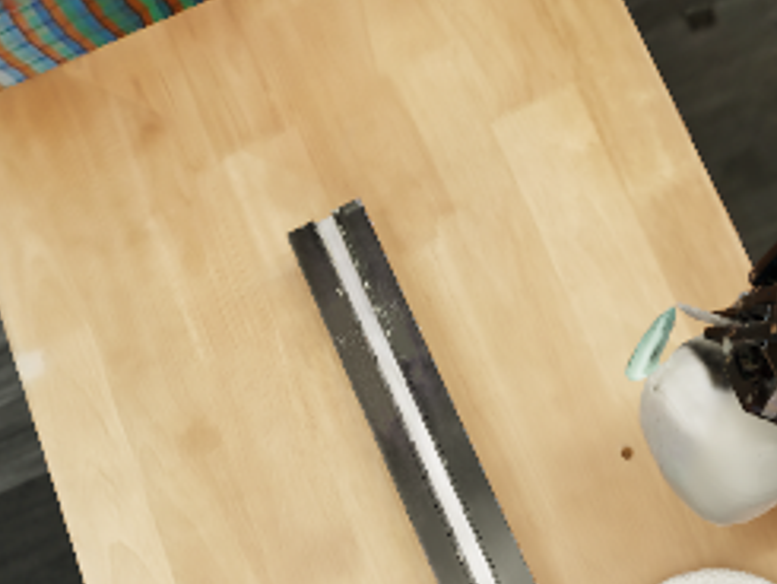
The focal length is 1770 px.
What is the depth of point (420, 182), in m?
1.493
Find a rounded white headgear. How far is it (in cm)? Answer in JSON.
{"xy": [759, 455], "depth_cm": 114.4}
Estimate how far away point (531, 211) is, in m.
1.465
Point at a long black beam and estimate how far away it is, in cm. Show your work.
Pixel: (467, 550)
Endpoints: (406, 509), (485, 473)
Apparent size = sqrt((485 - 406)^2 + (509 - 473)^2) = 87 px
Real size: about 6.6 cm
Distance from the camera = focal length * real size / apparent size = 1770 * 6.6 / 87 = 134.3 cm
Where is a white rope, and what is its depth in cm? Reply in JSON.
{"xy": [708, 576], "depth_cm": 133.5}
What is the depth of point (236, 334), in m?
1.487
